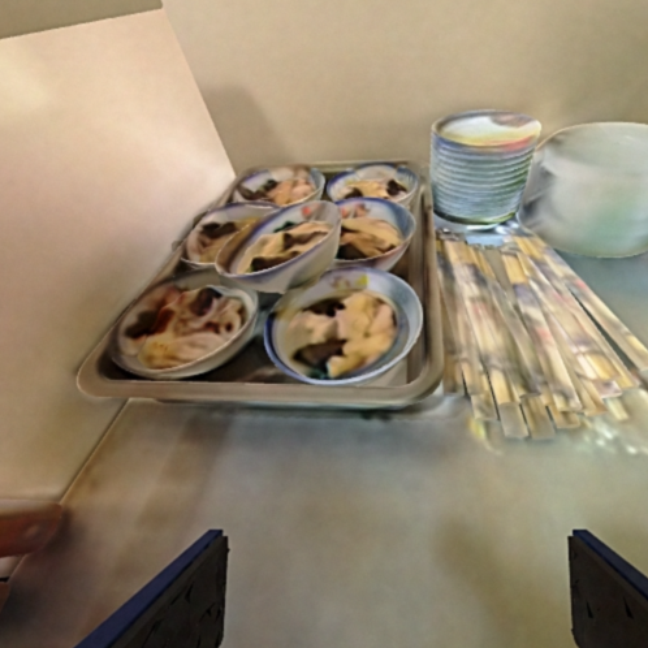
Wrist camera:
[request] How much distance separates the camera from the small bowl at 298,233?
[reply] ~0.310 m
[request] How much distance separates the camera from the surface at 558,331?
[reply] ~0.248 m
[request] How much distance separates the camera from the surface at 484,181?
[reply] ~0.321 m
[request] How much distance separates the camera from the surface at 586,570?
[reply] ~0.058 m
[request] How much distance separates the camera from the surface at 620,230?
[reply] ~0.275 m
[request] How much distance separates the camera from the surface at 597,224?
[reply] ~0.282 m
